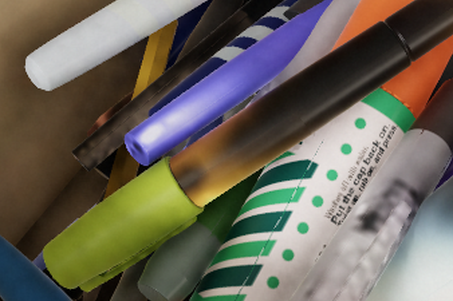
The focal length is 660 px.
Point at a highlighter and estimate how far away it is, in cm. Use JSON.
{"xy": [294, 102], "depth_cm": 13.7}
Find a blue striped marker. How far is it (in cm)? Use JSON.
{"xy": [19, 281], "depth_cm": 16.9}
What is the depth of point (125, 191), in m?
0.144
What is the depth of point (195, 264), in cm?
14.4
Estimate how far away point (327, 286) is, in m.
0.119
